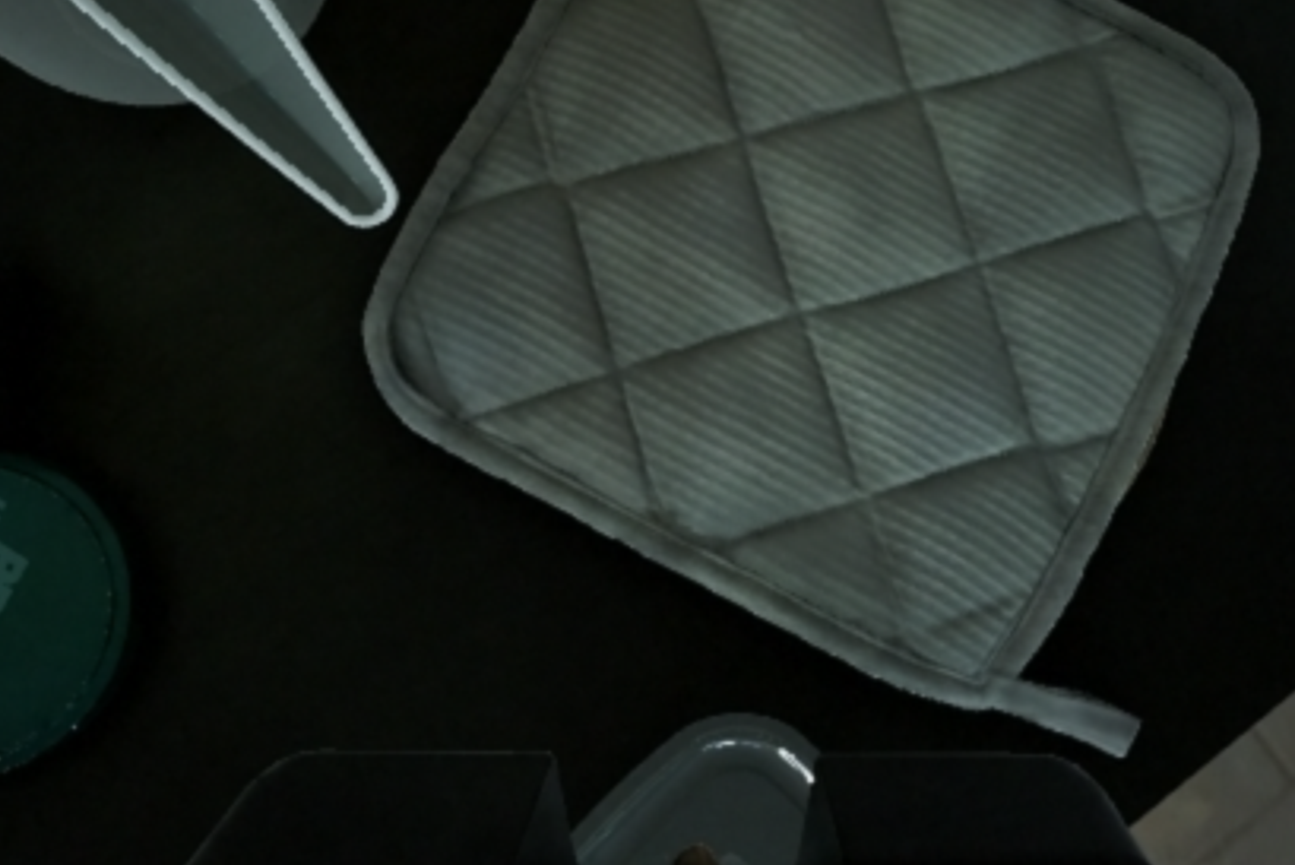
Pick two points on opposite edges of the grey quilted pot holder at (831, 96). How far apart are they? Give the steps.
Real size ≈ 20.8 cm
Edges: (490, 85), (1155, 417)
Apparent size = √((1155 - 490)² + (417 - 85)²) = 743 px
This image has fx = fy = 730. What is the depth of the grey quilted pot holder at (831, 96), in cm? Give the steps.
Depth = focal length × real size / apparent size = 730 × 20.8 / 743 = 20.4 cm
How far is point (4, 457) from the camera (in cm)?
19.7
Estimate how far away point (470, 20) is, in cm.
22.4
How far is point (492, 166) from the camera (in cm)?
20.3
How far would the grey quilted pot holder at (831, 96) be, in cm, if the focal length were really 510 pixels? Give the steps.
Depth = focal length × real size / apparent size = 510 × 20.8 / 743 = 14.3 cm
